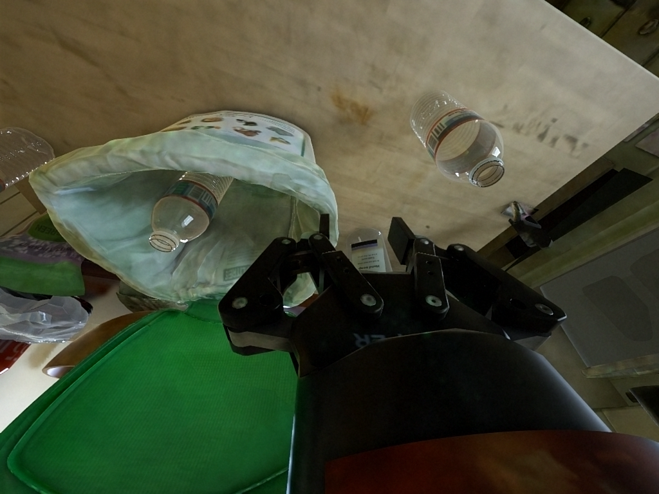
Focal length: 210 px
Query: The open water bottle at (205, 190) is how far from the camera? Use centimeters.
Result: I'd estimate 29.8 cm.
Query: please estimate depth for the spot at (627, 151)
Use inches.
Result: Close to 23.4 in.
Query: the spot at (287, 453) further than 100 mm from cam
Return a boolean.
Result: True
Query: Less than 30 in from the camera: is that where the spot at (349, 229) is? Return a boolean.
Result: True
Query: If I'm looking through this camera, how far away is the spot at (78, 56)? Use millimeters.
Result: I'd say 276 mm.
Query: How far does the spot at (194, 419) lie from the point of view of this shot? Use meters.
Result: Close to 0.215 m.
